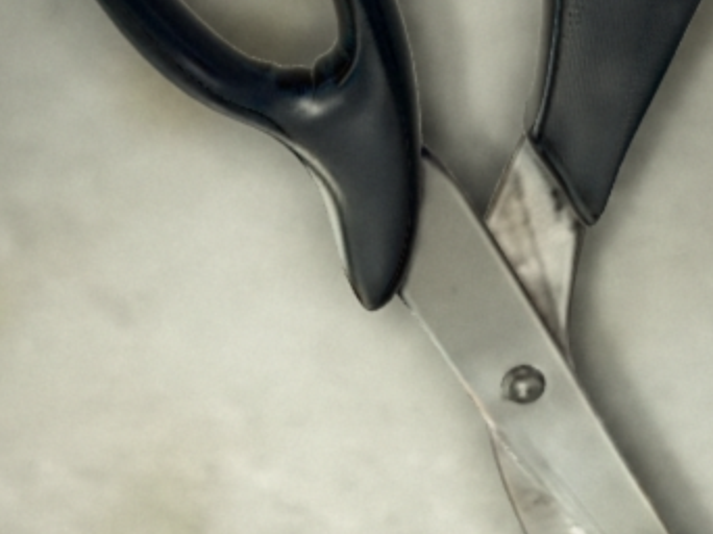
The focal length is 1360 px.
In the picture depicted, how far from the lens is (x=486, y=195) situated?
176mm

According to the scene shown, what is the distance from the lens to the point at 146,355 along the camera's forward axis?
0.189 metres

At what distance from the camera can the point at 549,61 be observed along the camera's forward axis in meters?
0.155

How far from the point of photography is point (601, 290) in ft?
0.600

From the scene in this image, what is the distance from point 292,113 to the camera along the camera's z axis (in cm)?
15.9

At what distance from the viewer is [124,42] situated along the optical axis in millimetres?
166

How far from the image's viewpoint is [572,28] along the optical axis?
0.502 ft

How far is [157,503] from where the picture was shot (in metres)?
0.202

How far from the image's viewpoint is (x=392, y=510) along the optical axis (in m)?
0.202
